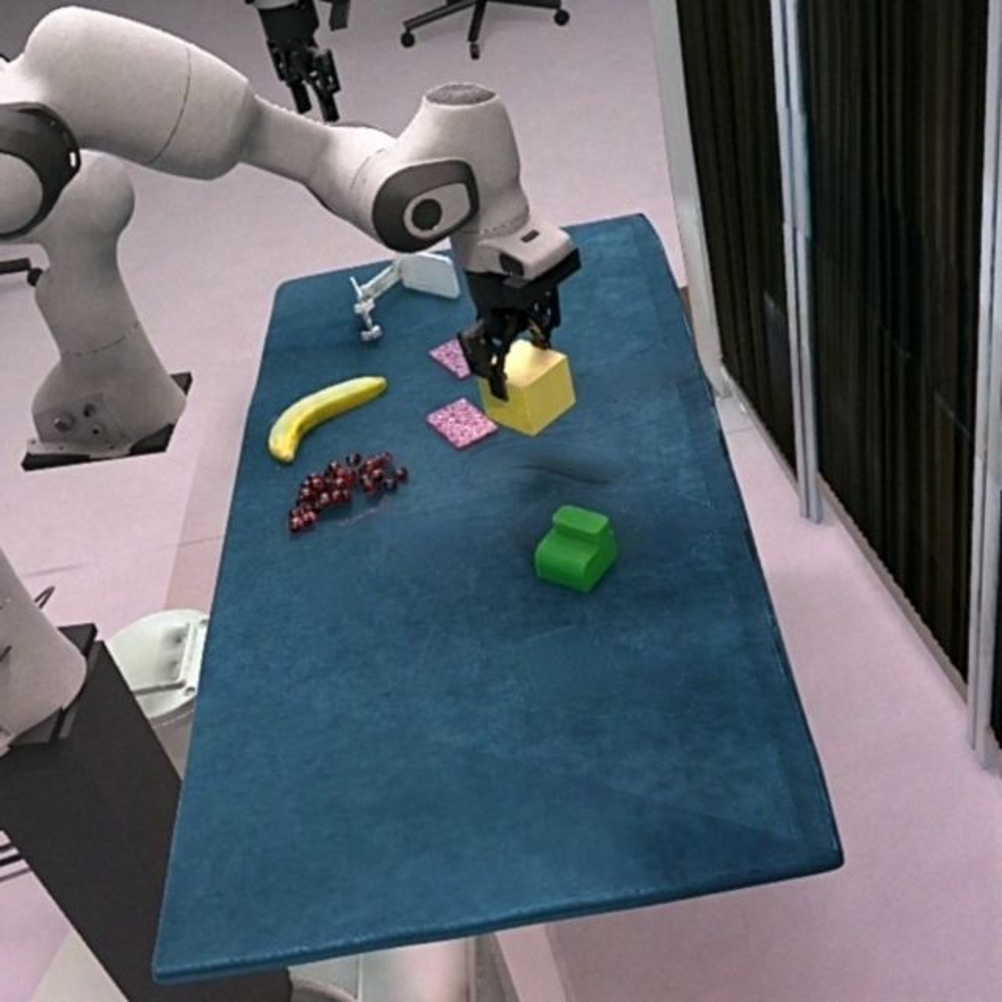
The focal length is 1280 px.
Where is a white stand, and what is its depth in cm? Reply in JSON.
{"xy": [431, 281], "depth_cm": 186.6}
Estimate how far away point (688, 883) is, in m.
1.059
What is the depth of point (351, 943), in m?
1.079
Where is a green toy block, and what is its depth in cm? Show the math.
Position in the image: (572, 537)
Opposite edges: (565, 585), (590, 511)
Apparent size = √((590 − 565)² + (585 − 511)²) = 78 px
Physical size ≈ 8.2 cm
Depth = focal length × physical size ÷ apparent size = 1280 × 8.2 ÷ 78 = 134.6 cm
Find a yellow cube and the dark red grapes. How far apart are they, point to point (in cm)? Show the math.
Yellow cube: pixel (553, 387), depth ≈ 142.7 cm
Dark red grapes: pixel (307, 506), depth ≈ 152.0 cm
Difference across the image ≈ 31.7 cm
Depth difference = 152.0 − 142.7 = 9.3 cm
Straight-line distance = √(difference across the image² + depth difference²) = √(31.7² + 9.3²) = 33.0 cm
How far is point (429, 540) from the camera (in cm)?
145.7
